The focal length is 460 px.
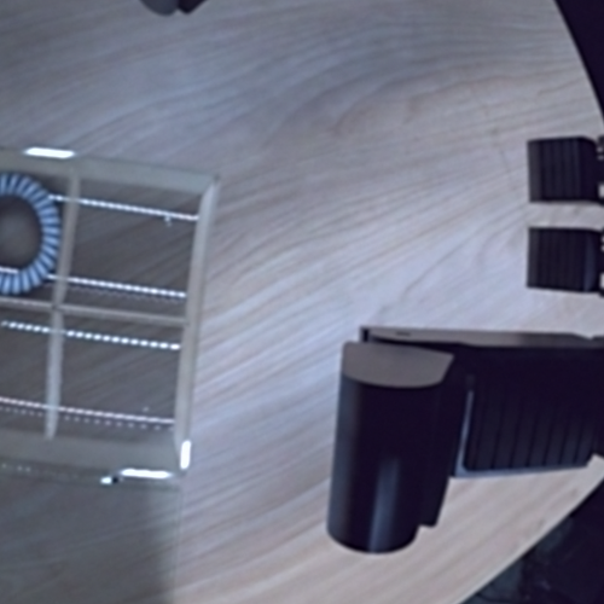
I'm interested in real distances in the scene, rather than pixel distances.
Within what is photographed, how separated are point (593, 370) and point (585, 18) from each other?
1483 millimetres

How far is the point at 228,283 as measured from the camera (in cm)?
21.9

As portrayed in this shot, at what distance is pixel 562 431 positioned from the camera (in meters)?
0.072

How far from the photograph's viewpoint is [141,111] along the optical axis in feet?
0.658

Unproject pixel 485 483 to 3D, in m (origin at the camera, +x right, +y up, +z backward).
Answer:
(0.128, -0.126, -0.283)

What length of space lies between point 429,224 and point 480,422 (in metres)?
0.201

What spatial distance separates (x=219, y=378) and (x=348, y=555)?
0.458 ft

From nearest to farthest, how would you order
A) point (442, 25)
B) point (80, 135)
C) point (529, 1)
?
1. point (80, 135)
2. point (442, 25)
3. point (529, 1)

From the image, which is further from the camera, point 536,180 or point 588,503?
point 588,503

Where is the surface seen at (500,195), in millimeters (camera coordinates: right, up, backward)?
(131, 70, -276)

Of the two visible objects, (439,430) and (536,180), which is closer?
(439,430)

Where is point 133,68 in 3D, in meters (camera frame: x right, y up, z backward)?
(-0.084, 0.118, -0.197)

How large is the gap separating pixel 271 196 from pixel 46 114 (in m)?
0.122

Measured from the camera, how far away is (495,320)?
277 mm

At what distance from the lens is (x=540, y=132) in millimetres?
290

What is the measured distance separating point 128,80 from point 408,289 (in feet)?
0.616

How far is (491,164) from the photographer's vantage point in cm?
27.3

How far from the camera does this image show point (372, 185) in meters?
0.243

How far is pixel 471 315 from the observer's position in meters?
0.270

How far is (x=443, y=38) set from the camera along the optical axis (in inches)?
10.20

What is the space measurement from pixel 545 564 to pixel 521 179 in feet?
4.583

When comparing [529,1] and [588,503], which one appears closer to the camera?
[529,1]

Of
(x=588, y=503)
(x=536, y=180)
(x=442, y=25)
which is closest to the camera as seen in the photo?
(x=536, y=180)
